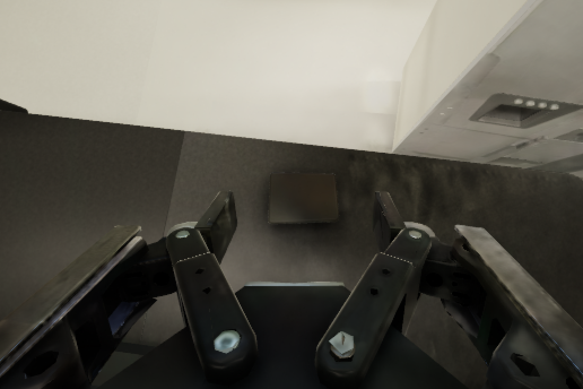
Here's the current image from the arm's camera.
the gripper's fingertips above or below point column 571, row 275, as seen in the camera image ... above
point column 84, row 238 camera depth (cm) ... 22
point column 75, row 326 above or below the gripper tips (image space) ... below
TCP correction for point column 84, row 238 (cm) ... 16 left, 5 down
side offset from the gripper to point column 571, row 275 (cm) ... 18 right
